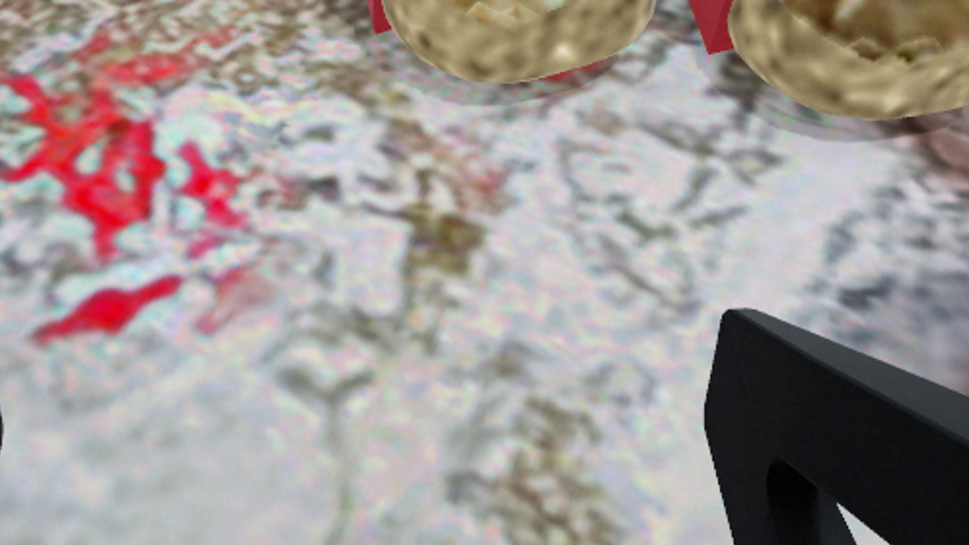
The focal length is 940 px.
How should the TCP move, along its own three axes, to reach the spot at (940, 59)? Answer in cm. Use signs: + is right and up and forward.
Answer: [13.0, -1.1, 12.6]
